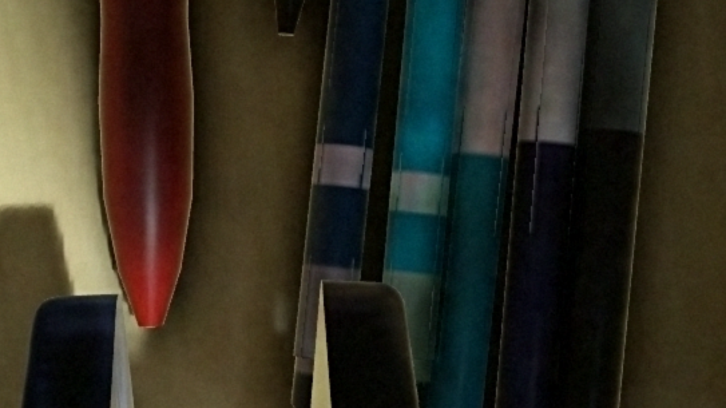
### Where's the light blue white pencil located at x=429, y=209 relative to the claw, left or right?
Right

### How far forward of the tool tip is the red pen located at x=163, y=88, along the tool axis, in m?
0.042 m

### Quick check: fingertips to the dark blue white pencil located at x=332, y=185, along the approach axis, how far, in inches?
1.5 in

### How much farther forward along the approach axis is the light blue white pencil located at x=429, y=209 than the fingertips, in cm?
3.5 cm

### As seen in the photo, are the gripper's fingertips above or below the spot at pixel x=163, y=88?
Below

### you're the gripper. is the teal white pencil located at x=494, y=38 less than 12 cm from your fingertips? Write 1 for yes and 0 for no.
1

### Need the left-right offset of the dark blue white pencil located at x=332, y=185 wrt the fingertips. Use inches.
Right by 0.5 in

